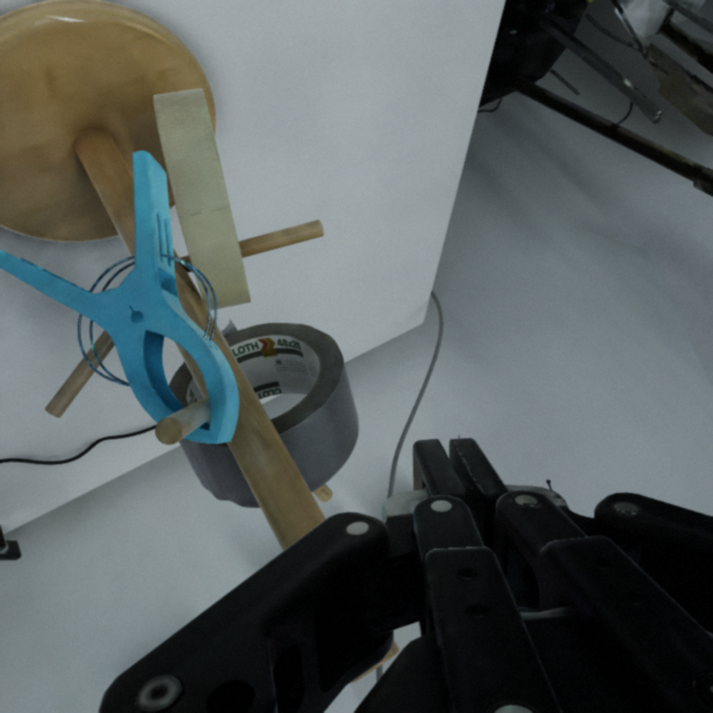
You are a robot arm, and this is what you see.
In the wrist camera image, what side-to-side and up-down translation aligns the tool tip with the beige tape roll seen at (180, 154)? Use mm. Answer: 96 to the left, then 98 up
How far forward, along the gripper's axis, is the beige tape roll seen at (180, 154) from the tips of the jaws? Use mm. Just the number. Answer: 138
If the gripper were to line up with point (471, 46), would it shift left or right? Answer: right
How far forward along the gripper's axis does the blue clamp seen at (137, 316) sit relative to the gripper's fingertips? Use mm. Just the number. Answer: 93
